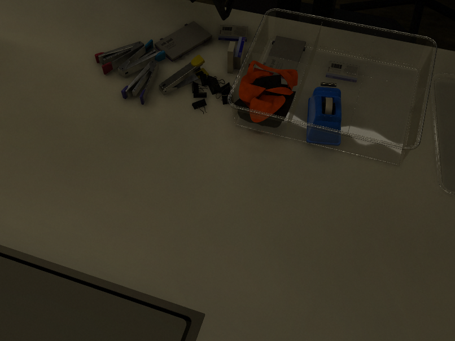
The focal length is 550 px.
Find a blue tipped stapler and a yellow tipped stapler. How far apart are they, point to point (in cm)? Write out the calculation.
Blue tipped stapler: at (132, 64), depth: about 99.8 cm
Yellow tipped stapler: at (183, 78), depth: about 96.8 cm
Offset in the image plane: about 9.6 cm
Depth offset = 99.8 - 96.8 = 3.0 cm
Distance = sqrt(offset in the image plane^2 + depth offset^2) = sqrt(9.6^2 + 3.0^2) = 10.1 cm
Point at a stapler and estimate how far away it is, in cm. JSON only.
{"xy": [114, 61], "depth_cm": 100.6}
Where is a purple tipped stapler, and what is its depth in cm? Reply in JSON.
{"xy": [140, 79], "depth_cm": 97.8}
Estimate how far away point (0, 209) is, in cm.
85.9
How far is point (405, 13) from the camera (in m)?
2.164
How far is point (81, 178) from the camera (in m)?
0.884
